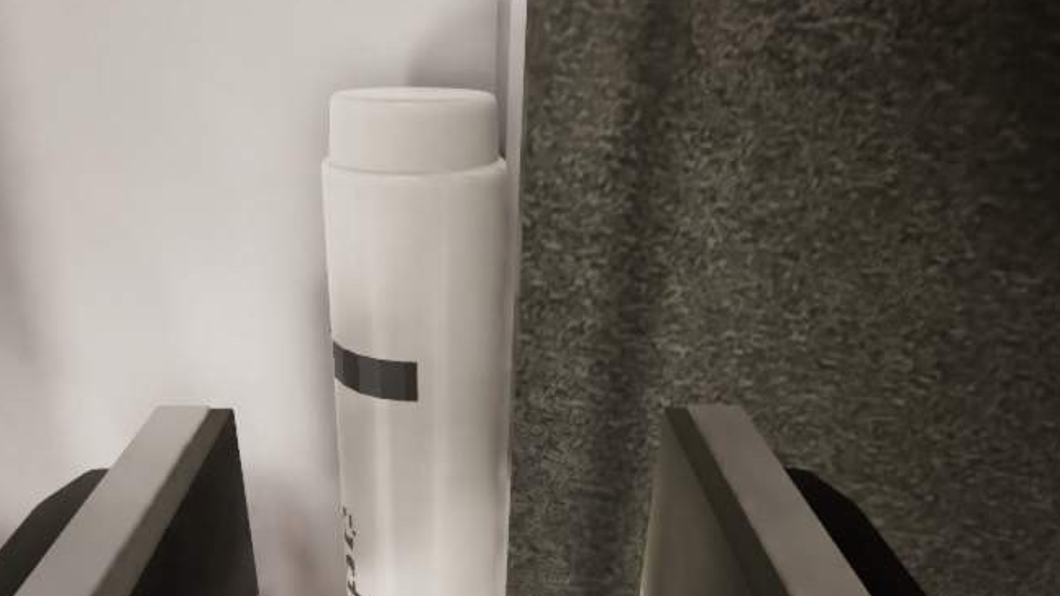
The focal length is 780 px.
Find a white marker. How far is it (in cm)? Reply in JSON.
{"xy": [406, 286], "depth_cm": 5.9}
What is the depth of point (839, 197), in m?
0.681
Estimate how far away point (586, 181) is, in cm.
71.9
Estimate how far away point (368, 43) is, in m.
0.068
